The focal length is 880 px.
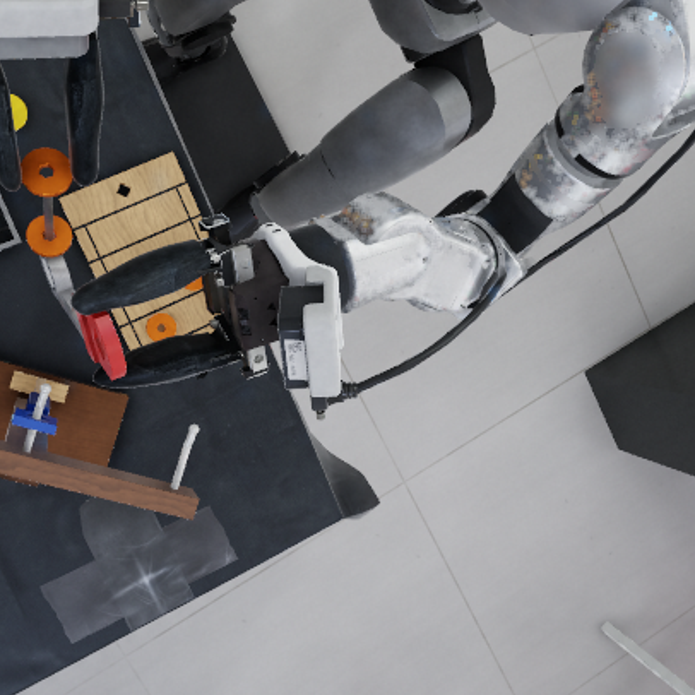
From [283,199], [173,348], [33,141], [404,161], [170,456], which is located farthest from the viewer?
[283,199]

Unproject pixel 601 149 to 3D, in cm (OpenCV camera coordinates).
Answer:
(16.1, -12.5, 57.0)

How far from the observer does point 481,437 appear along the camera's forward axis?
1731 mm

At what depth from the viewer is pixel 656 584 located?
1.898m

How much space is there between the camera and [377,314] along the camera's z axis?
163.6 centimetres

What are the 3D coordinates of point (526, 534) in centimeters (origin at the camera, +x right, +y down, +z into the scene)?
(35.9, 38.0, 178.5)

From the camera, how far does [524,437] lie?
1.761m

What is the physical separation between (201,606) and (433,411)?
56.8cm

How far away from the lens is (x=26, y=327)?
727mm

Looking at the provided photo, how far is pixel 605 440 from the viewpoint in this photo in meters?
1.820

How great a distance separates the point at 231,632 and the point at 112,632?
0.881 meters

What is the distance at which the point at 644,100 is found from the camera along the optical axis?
52.7 centimetres

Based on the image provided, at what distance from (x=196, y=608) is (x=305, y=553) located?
224mm

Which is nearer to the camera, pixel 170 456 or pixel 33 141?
pixel 33 141

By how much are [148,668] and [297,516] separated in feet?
3.005

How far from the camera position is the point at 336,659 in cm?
168.3

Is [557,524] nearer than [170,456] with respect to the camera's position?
No
